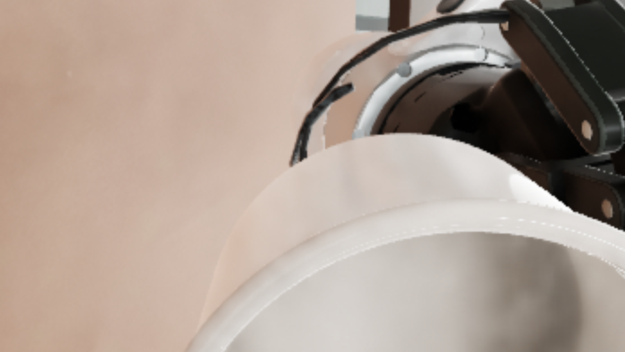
How far away does pixel 315,167 sit from the point where this was shot? Use a full sentence.
Answer: Pixel 315,167 lies at roughly 19.2 cm from the camera.
Report the point-to-point distance between pixel 387,40 and pixel 119,333. Use a full sentence.
Answer: From pixel 387,40 to pixel 119,333 it is 62.7 cm.
Which one is more in the foreground, pixel 604,331 or pixel 227,78? Use a full sentence.
Answer: Comparing how far pixel 604,331 and pixel 227,78 are from the camera, the nearer is pixel 604,331.
Which of pixel 117,327 and pixel 387,40 is at the greater distance from the camera? Use a full sentence.
Answer: Of pixel 117,327 and pixel 387,40, the one farther from the camera is pixel 117,327.
Distance of pixel 119,333 from the lens? Use a full sentence.
Answer: From where the picture was taken, pixel 119,333 is about 82.2 cm away.
